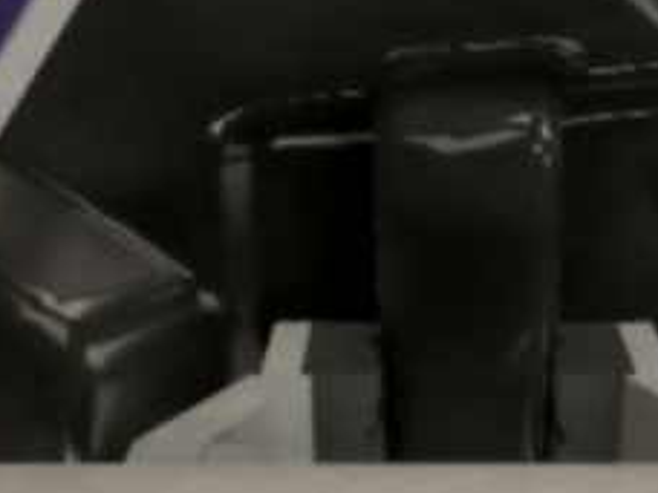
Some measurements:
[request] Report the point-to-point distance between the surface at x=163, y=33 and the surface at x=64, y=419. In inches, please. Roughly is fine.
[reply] Close to 2 inches.
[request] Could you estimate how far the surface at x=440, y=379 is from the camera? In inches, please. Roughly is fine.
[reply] Around 5 inches.
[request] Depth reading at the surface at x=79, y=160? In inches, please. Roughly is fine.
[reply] Estimated at 6 inches.
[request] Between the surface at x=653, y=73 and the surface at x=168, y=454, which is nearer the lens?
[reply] The nearer one is the surface at x=168, y=454.
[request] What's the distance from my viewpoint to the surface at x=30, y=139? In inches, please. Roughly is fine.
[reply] Looks like 6 inches.
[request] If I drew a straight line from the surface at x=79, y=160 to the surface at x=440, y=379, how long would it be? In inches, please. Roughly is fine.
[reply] Estimated: 2 inches.
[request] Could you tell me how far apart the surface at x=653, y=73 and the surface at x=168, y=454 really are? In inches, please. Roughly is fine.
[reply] The distance is about 3 inches.
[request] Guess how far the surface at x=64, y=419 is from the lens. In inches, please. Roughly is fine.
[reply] Approximately 6 inches.
